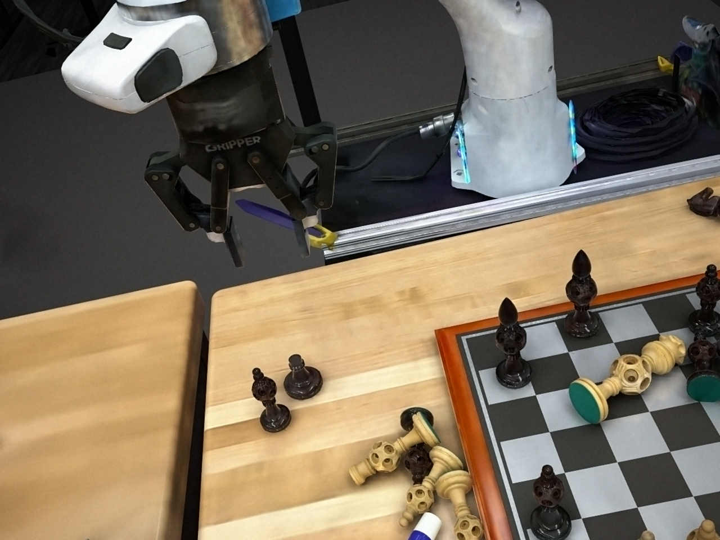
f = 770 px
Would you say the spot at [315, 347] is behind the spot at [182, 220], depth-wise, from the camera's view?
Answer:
yes
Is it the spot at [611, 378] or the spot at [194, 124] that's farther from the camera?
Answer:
The spot at [611, 378], by depth.
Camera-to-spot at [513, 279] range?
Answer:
I'd say 30.8 in.
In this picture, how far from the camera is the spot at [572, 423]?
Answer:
Close to 24.0 in.
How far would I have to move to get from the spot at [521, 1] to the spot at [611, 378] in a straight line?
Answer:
Close to 19.8 in.
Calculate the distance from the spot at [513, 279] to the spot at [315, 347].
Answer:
My estimate is 8.3 in.
